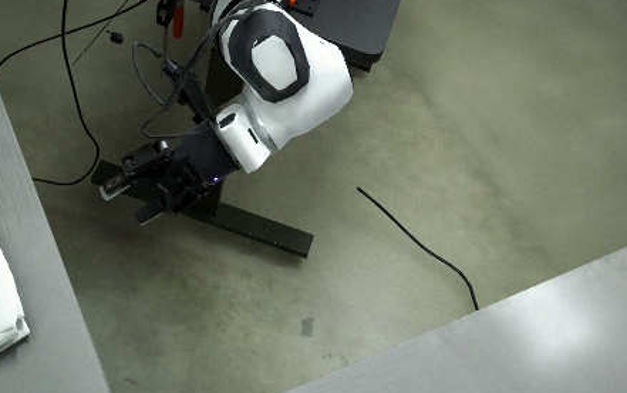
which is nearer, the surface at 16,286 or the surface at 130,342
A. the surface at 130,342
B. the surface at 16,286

B

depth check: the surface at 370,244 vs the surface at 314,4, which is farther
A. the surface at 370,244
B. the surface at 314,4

A

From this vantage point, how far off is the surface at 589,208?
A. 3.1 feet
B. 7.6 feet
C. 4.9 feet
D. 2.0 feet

B

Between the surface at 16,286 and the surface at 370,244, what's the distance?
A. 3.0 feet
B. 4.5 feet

B

